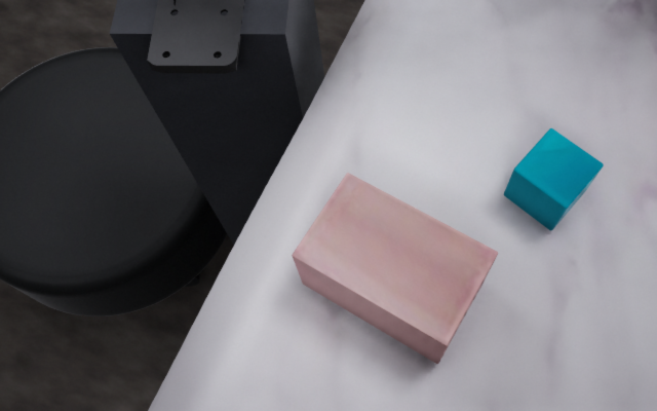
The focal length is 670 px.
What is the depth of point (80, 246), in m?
1.01
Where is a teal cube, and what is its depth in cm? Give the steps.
Pixel: (567, 179)
Endpoints: (525, 212), (576, 144)
Apparent size = √((576 - 525)² + (212 - 144)²) = 85 px
True size ≈ 5.3 cm
Distance from the camera = focal length × true size / apparent size = 670 × 5.3 / 85 = 41.8 cm
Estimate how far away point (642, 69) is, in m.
0.47
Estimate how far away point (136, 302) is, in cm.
108.3
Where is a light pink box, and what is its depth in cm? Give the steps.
Pixel: (376, 279)
Endpoints: (313, 222), (469, 308)
Apparent size = √((469 - 313)² + (308 - 222)²) = 178 px
True size ≈ 9.9 cm
Distance from the camera = focal length × true size / apparent size = 670 × 9.9 / 178 = 37.3 cm
